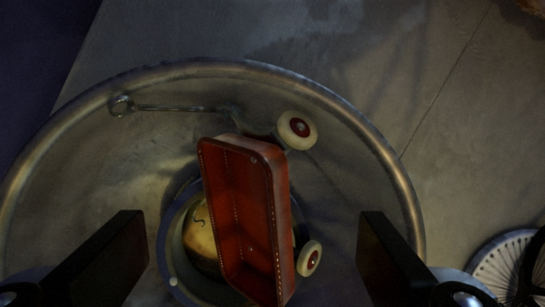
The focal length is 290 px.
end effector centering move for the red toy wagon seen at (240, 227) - 13 mm to the left, then 37 mm down.
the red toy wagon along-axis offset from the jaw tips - 63 mm.
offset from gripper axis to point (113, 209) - 90 mm to the left, then 25 mm down.
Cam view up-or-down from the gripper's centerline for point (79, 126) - Up.
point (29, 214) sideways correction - 102 mm to the left.
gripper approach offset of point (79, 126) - 22 mm.
